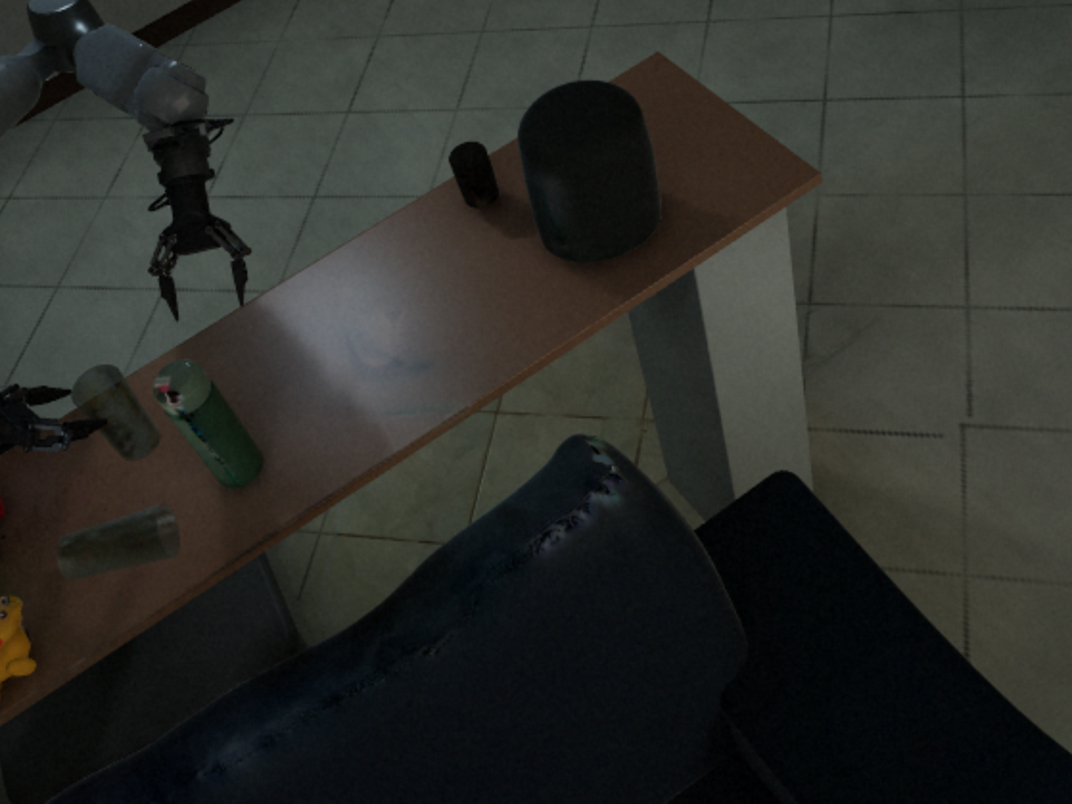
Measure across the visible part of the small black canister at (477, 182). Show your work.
Real span: about 10.3 cm
Edge pixels: (462, 143), (487, 205)
Span in the image = sqrt((487 - 462)^2 + (205 - 143)^2) = 67 px
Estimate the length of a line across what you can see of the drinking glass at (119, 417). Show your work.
Real span: about 14.4 cm
Edge pixels: (86, 372), (147, 454)
Span in the image = sqrt((147 - 86)^2 + (454 - 372)^2) = 102 px
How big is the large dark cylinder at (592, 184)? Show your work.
Real span: about 25.1 cm
Edge pixels: (572, 82), (607, 258)
Span in the image = sqrt((607 - 572)^2 + (258 - 82)^2) = 179 px
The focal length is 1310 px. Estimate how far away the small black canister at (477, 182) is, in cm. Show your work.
Distance = focal length * real span / span in the image = 1310 * 10.3 / 67 = 201.4 cm
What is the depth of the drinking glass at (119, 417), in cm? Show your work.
Distance = focal length * real span / span in the image = 1310 * 14.4 / 102 = 184.9 cm
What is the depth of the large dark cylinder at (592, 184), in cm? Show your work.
Distance = focal length * real span / span in the image = 1310 * 25.1 / 179 = 183.7 cm
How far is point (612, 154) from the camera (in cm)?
170.0
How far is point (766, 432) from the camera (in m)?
2.242
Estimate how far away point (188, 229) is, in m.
1.714
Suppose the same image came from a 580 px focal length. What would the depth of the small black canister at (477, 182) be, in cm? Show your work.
Distance = focal length * real span / span in the image = 580 * 10.3 / 67 = 89.2 cm
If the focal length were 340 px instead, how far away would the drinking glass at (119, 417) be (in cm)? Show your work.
Distance = focal length * real span / span in the image = 340 * 14.4 / 102 = 48.0 cm
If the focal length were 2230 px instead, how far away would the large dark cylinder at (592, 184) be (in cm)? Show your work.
Distance = focal length * real span / span in the image = 2230 * 25.1 / 179 = 312.7 cm
